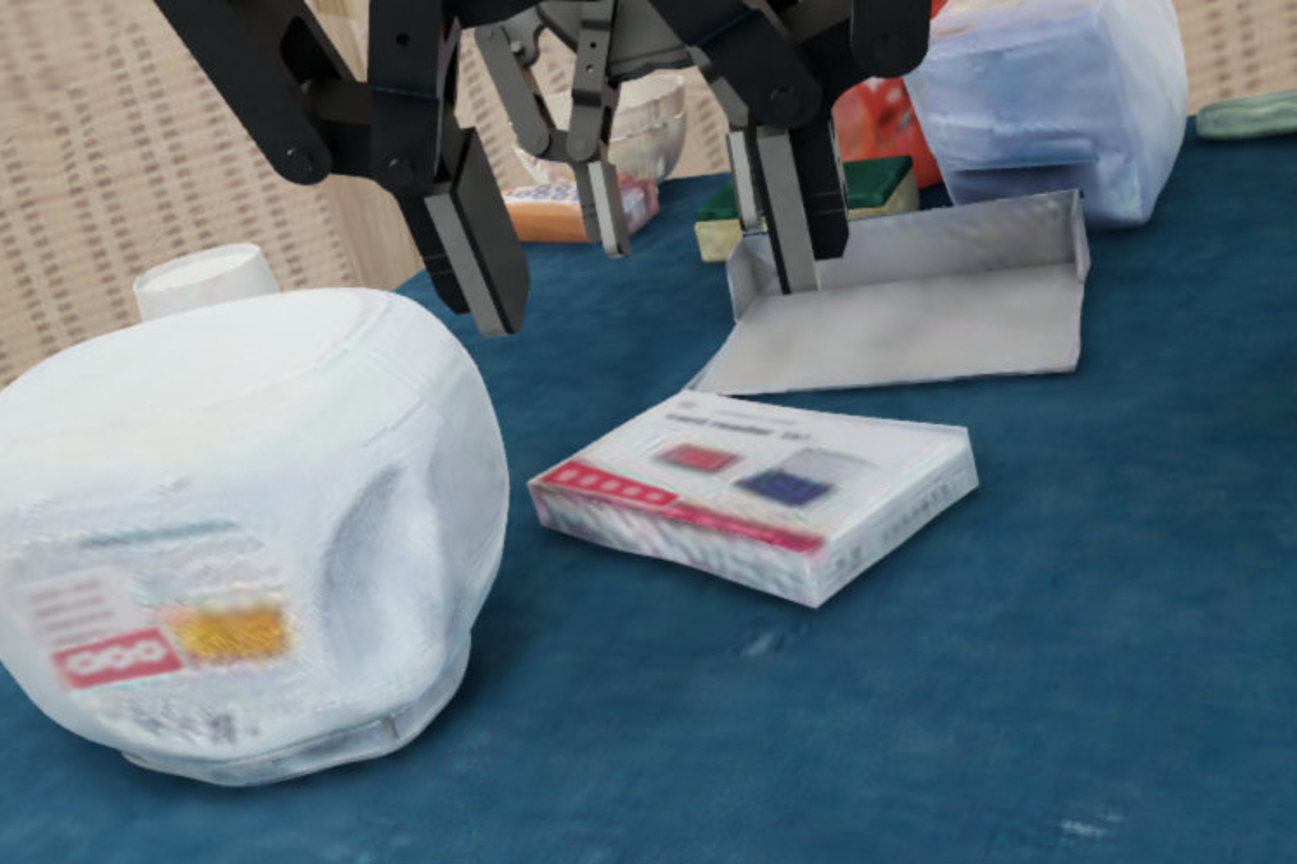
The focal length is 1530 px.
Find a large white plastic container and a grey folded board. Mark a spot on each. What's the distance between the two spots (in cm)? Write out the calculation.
Large white plastic container: at (340, 515), depth ≈ 41.4 cm
Grey folded board: at (989, 288), depth ≈ 68.0 cm
Offset across the image ≈ 27.5 cm
Depth offset = 68.0 - 41.4 = 26.6 cm
Total distance = √(offset across the image² + depth offset²) = √(27.5² + 26.6²) = 38.3 cm
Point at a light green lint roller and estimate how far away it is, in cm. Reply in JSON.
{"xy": [1226, 123], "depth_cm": 78.8}
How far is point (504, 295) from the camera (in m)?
0.299
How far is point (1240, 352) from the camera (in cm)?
56.3
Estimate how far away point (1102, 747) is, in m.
0.379
